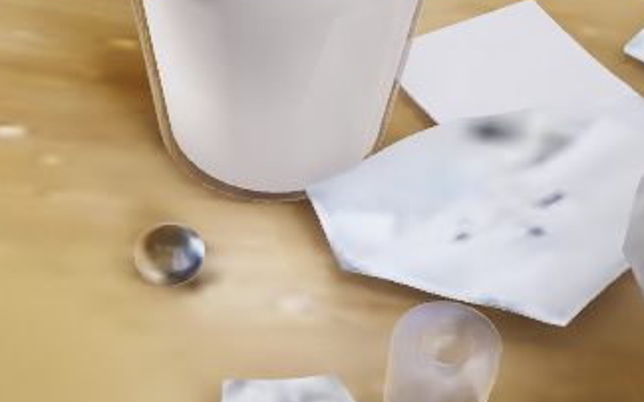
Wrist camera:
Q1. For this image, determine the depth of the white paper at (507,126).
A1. around 0.345 m

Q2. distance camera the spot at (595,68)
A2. around 0.365 m

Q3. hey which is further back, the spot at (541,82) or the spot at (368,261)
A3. the spot at (541,82)

